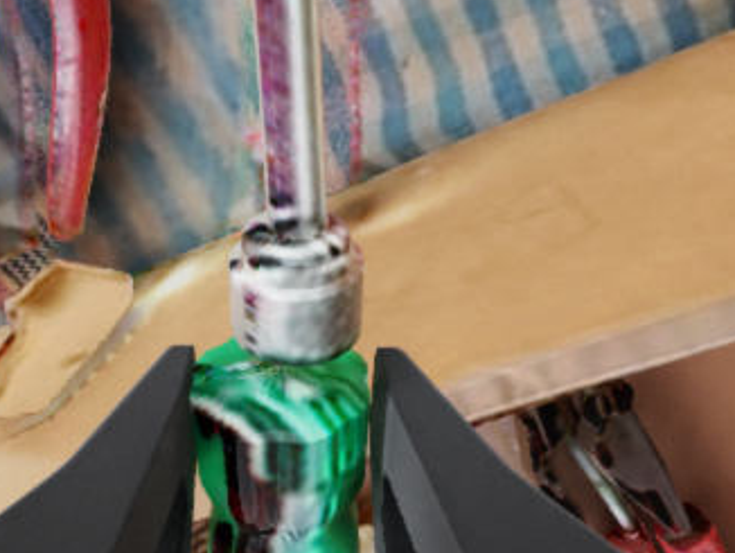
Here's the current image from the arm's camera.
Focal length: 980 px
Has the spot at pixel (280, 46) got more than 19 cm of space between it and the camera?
No.
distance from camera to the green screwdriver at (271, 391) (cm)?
Around 10.1 cm.
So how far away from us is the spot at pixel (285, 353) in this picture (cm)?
Around 9.4 cm.
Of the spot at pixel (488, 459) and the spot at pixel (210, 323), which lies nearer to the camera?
The spot at pixel (488, 459).
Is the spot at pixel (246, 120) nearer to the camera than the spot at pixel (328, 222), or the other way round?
The spot at pixel (328, 222).
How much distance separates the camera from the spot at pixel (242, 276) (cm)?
Around 9.2 cm.
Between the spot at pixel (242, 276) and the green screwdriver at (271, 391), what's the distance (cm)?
Around 1.5 cm.
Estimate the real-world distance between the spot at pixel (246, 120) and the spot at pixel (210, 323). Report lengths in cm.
Around 5.0 cm.
